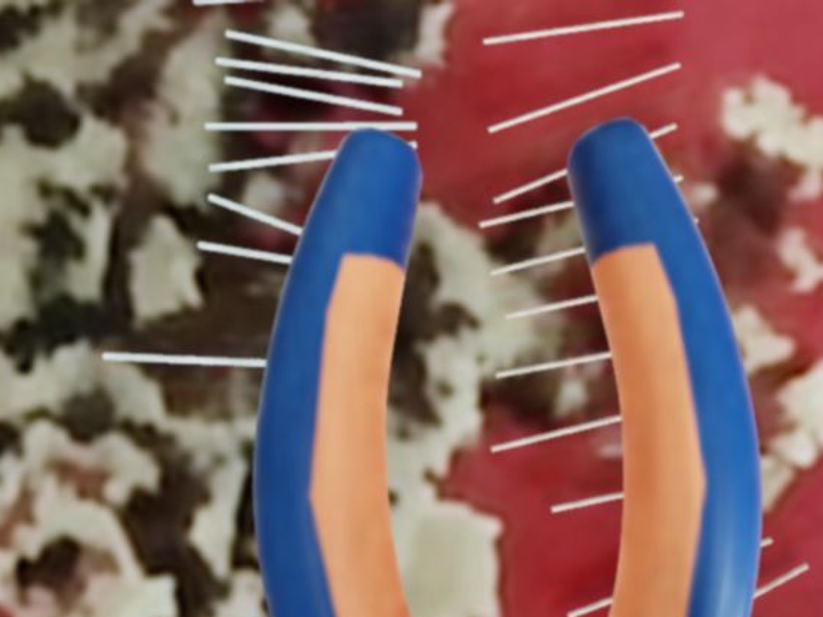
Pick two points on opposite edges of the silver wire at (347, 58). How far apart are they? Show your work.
True span ~ 3.7 cm
Endpoints: (225, 33), (421, 74)
Span in the image = sqrt((421 - 225)**2 + (74 - 33)**2) = 200 px
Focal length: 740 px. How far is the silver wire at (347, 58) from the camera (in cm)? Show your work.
Depth = focal length * true span / span in the image = 740 * 3.7 / 200 = 13.7 cm
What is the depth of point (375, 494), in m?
0.085
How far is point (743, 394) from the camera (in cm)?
8.3
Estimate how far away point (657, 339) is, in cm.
8.3
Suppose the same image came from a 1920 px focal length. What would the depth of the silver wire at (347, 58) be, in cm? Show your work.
Depth = focal length * true span / span in the image = 1920 * 3.7 / 200 = 35.5 cm
